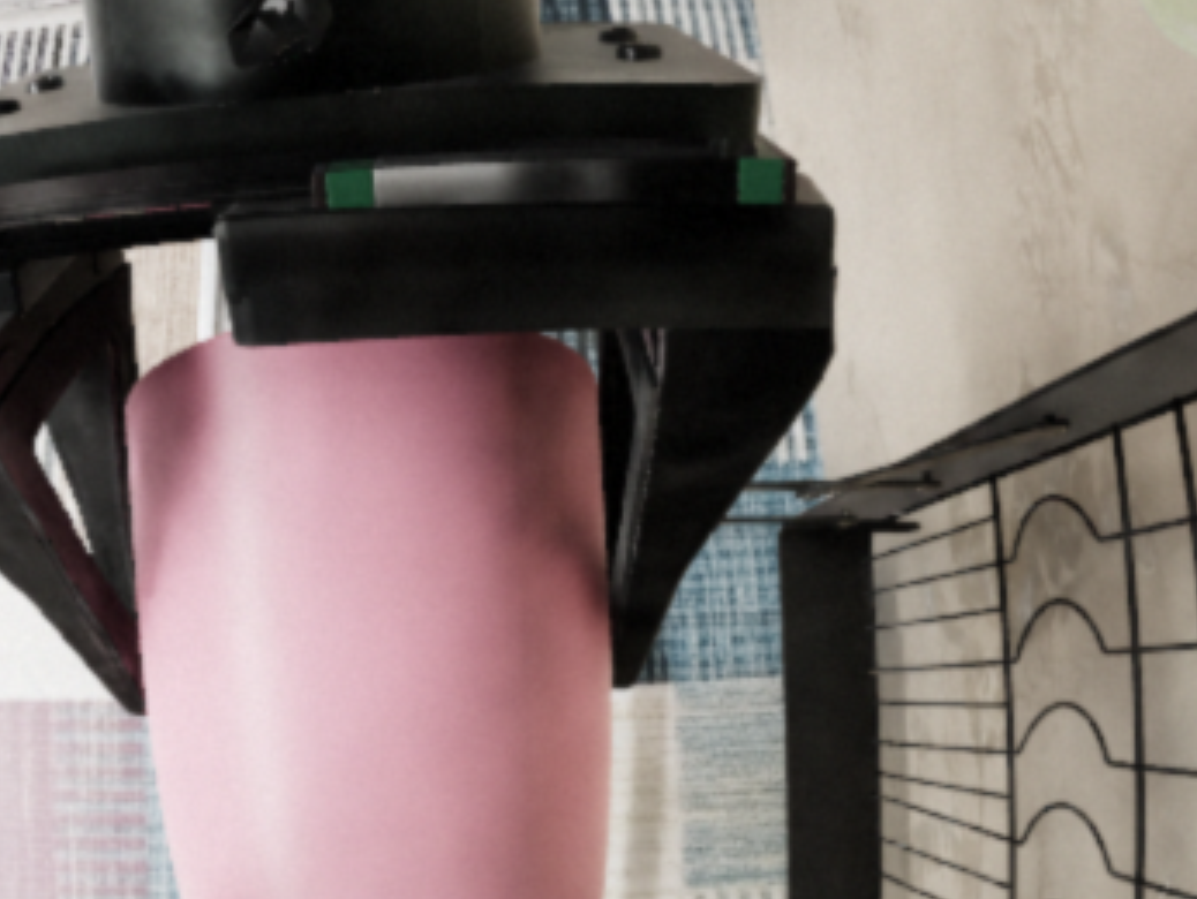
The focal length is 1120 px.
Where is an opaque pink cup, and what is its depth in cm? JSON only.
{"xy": [403, 893], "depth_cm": 14.0}
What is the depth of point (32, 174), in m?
0.11
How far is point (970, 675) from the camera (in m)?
0.47
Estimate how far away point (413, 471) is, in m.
0.15
